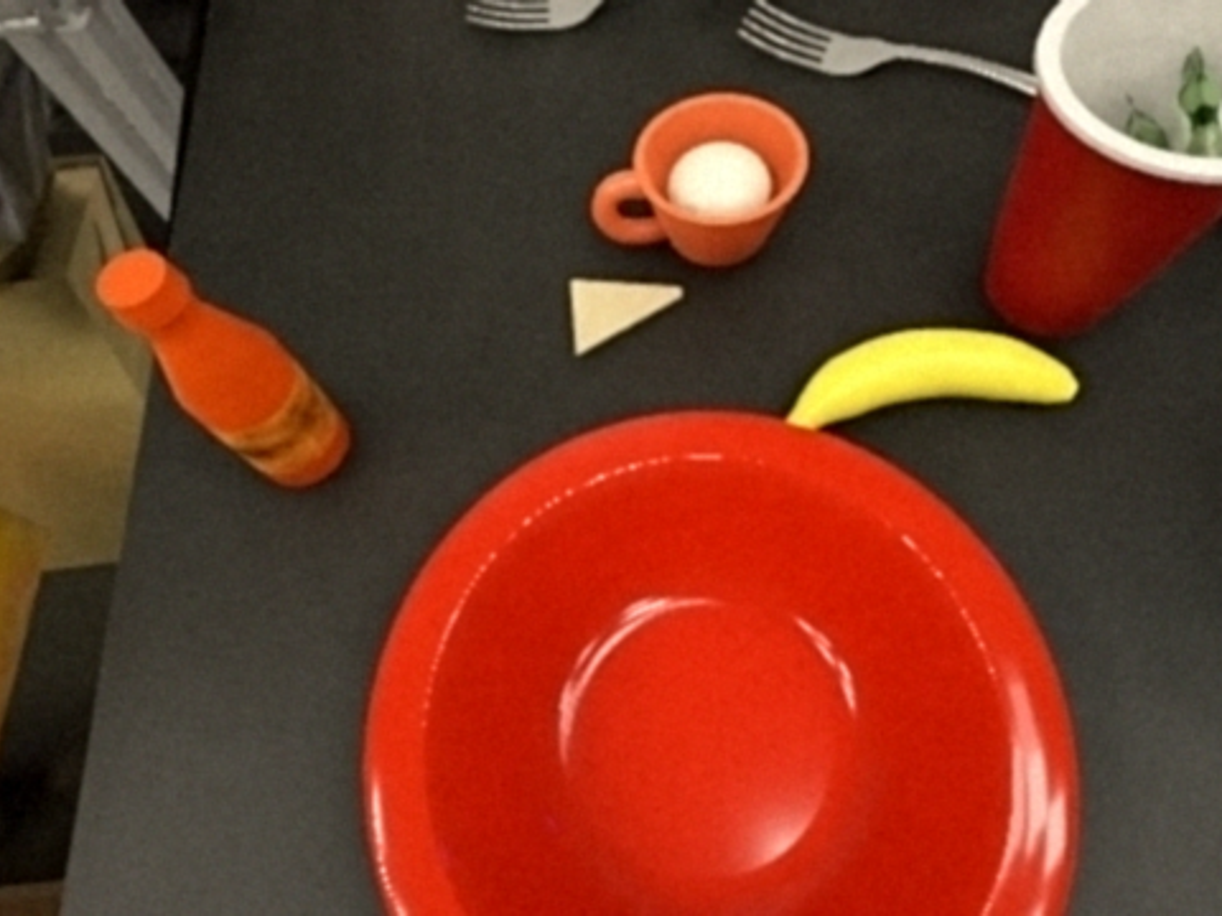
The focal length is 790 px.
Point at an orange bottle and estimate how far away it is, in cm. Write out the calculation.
Position in the image: (278, 436)
Edges: (183, 404), (259, 328)
Size in pixels = √((259 − 183)² + (404 − 328)²) = 107 px
True size ≈ 3.2 cm
Distance = focal length × true size ÷ size in pixels = 790 × 3.2 ÷ 107 = 23.6 cm
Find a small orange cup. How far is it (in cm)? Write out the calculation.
Position in the image: (670, 136)
Edges: (664, 239), (757, 99)
Size in pixels = √((757 − 664)² + (239 − 99)²) = 168 px
True size ≈ 6.1 cm
Distance = focal length × true size ÷ size in pixels = 790 × 6.1 ÷ 168 = 28.7 cm
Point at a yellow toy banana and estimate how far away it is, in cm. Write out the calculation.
Position in the image: (986, 367)
Edges: (807, 386), (1053, 358)
Size in pixels = √((1053 − 807)² + (386 − 358)²) = 248 px
True size ≈ 8.3 cm
Distance = focal length × true size ÷ size in pixels = 790 × 8.3 ÷ 248 = 26.4 cm
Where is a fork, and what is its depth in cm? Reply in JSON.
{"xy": [861, 54], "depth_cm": 35.5}
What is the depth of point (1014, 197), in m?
0.26
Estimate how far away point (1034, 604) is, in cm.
25.4
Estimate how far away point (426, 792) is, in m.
0.20
